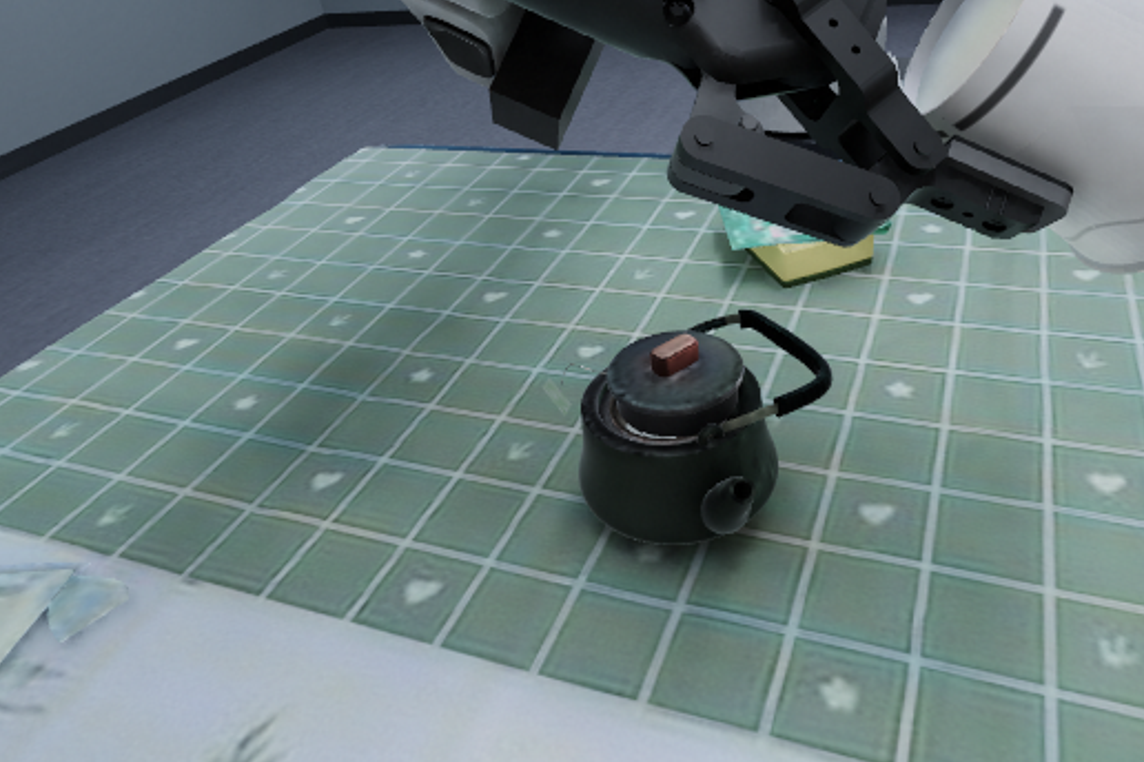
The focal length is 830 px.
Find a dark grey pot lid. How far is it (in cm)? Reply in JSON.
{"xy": [675, 375], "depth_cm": 36.1}
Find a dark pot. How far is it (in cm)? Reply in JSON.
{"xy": [710, 488], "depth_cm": 35.5}
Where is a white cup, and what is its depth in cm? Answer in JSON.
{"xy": [1058, 21], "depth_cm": 20.2}
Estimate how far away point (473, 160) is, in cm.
82.1
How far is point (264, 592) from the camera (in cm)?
39.1
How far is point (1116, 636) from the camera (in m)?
0.323
